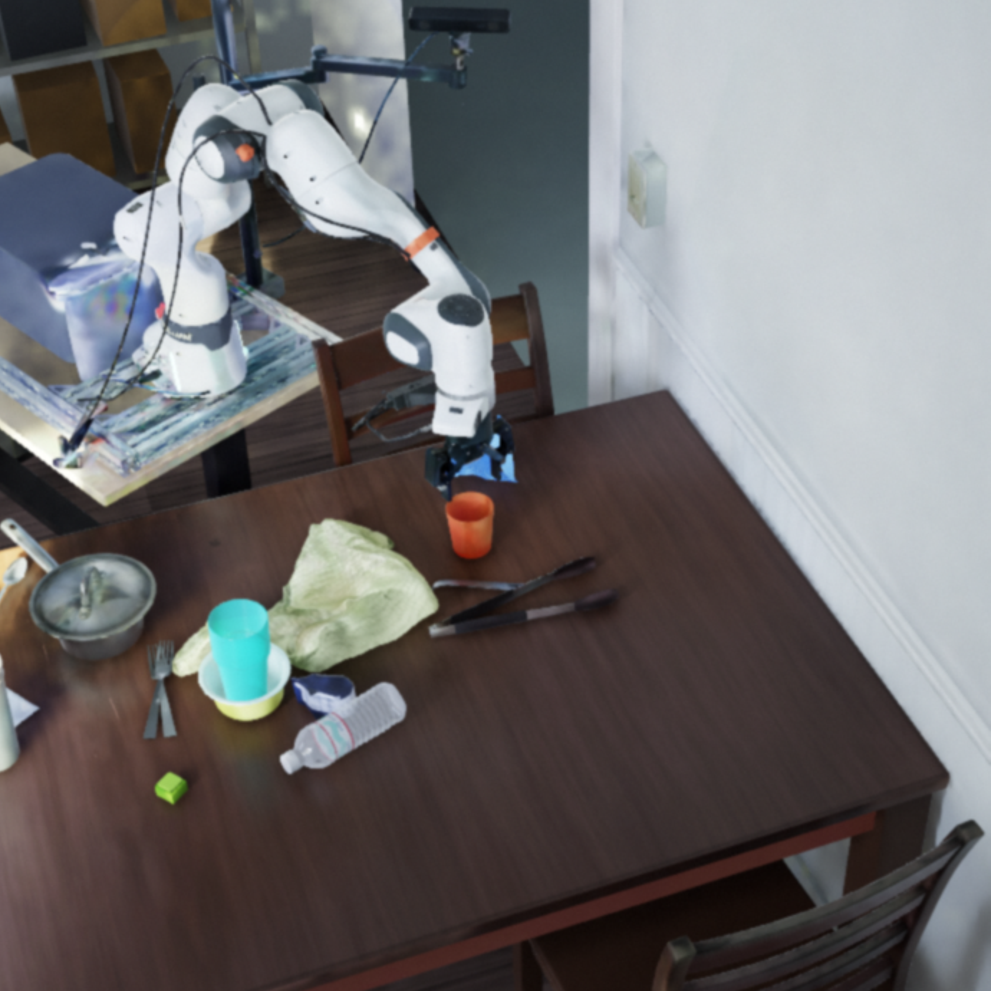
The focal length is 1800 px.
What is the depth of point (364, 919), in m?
2.358
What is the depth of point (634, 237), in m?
3.259
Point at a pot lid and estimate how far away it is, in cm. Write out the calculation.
Location: (121, 596)
Edges: (30, 612), (154, 581)
Apparent span = √((154 - 30)² + (612 - 581)²) = 128 px
Real span ≈ 19.3 cm
Distance = focal length · real span / apparent span = 1800 · 19.3 / 128 = 271.4 cm
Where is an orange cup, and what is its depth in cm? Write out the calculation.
Location: (464, 514)
Edges: (469, 492), (469, 558)
Apparent span = 558 - 492 = 66 px
Real span ≈ 10.6 cm
Distance = focal length · real span / apparent span = 1800 · 10.6 / 66 = 289.1 cm
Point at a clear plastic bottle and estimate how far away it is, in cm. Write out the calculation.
Location: (346, 730)
Edges: (297, 757), (400, 695)
Apparent span = √((400 - 297)² + (757 - 695)²) = 120 px
Real span ≈ 17.5 cm
Distance = focal length · real span / apparent span = 1800 · 17.5 / 120 = 262.5 cm
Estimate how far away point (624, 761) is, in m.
2.545
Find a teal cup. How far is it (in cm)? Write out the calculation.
Location: (229, 634)
Edges: (211, 652), (271, 646)
Apparent span = √((271 - 211)² + (652 - 646)²) = 60 px
Real span ≈ 8.6 cm
Distance = focal length · real span / apparent span = 1800 · 8.6 / 60 = 258.0 cm
